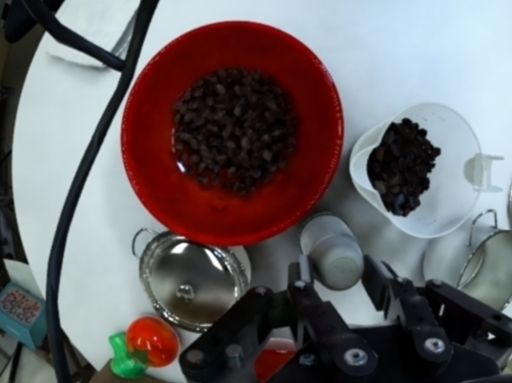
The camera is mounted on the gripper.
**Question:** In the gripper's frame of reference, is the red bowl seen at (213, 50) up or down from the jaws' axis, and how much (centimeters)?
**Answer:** The gripper should go 15.6 cm up.

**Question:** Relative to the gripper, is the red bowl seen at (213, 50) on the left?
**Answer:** yes

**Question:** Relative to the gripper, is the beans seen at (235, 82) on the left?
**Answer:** yes

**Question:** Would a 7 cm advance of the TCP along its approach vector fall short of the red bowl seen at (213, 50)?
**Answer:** no

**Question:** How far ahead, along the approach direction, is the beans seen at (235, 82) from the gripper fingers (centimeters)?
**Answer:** Still 5.8 cm.

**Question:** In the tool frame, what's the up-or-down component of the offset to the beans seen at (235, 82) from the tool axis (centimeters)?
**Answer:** You need 13.3 cm up.

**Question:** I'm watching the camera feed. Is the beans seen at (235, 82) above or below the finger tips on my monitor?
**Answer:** The beans seen at (235, 82) appears above the finger tips in the picture.

